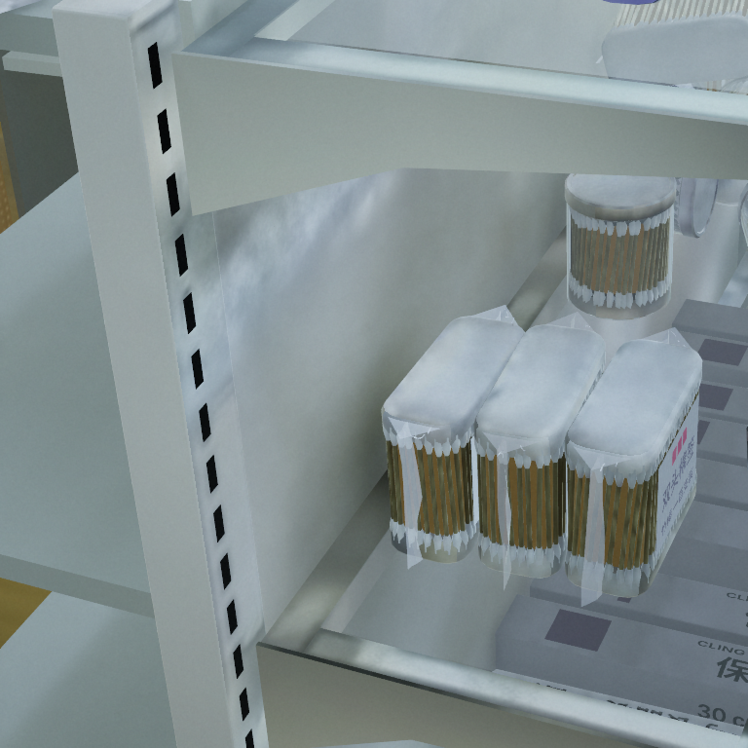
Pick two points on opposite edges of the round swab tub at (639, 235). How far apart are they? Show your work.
True size ≈ 5.7 cm
Edge pixels: (566, 246), (672, 250)
Apparent size = sqrt((672 - 566)^2 + (250 - 246)^2) = 106 px
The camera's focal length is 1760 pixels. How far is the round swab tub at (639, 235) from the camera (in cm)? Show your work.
Depth = focal length * true size / apparent size = 1760 * 5.7 / 106 = 94.6 cm
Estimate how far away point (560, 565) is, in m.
0.783
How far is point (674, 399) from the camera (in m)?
0.757
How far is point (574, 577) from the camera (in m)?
0.772
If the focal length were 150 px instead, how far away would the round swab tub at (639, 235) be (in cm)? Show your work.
Depth = focal length * true size / apparent size = 150 * 5.7 / 106 = 8.1 cm
